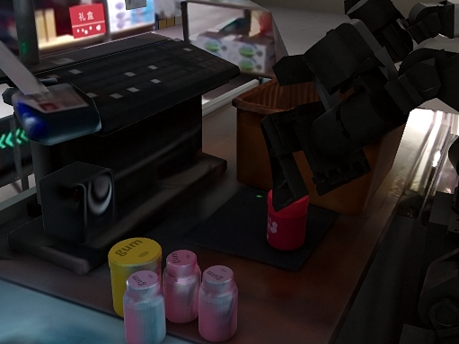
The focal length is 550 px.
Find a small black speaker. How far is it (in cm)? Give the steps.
Position in the image: (66, 216)
Endpoints: (75, 161), (80, 244)
Apparent size = sqrt((80 - 75)^2 + (244 - 161)^2) = 83 px
Actual size: about 13.1 cm
Depth = focal length * actual size / apparent size = 550 * 13.1 / 83 = 86.8 cm
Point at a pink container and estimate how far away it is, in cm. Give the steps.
Position in the image: (145, 316)
Endpoints: (124, 319), (165, 316)
Apparent size = sqrt((165 - 124)^2 + (319 - 316)^2) = 41 px
Actual size: about 4.7 cm
Depth = focal length * actual size / apparent size = 550 * 4.7 / 41 = 63.0 cm
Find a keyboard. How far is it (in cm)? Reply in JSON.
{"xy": [182, 64], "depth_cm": 99.5}
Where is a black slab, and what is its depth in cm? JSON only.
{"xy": [235, 223], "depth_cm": 94.7}
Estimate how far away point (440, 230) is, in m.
1.000
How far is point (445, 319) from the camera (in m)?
0.588
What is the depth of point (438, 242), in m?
1.009
